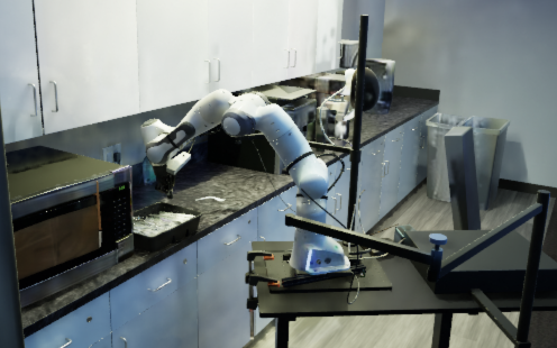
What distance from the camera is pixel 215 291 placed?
8.452ft

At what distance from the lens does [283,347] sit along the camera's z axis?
2.213m

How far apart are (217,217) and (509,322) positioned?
49.24 inches

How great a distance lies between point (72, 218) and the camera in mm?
1844

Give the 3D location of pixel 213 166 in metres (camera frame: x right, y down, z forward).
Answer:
(-0.361, -0.041, 3.254)

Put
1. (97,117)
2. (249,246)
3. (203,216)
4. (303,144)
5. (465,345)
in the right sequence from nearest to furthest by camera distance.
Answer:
(303,144) → (97,117) → (203,216) → (249,246) → (465,345)

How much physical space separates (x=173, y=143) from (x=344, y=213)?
1.930 meters

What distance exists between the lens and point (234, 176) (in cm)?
308.7

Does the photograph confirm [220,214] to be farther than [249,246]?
No

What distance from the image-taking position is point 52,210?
5.821 ft

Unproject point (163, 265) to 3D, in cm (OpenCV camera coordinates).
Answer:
(-43.5, 34.5, 221.8)

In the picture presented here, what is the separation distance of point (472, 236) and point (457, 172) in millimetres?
1299

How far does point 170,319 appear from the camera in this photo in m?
2.317

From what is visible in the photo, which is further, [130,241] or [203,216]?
[203,216]

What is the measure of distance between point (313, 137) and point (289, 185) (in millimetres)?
920

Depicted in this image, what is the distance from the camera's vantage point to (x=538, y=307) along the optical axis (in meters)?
1.989

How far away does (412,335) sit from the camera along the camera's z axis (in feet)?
10.193

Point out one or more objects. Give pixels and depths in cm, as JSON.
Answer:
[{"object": "counter drawer", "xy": [70, 340], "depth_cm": 183.3}, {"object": "black container", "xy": [177, 232], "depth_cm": 226.5}, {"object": "cabinet door", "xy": [69, 21], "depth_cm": 196.9}]
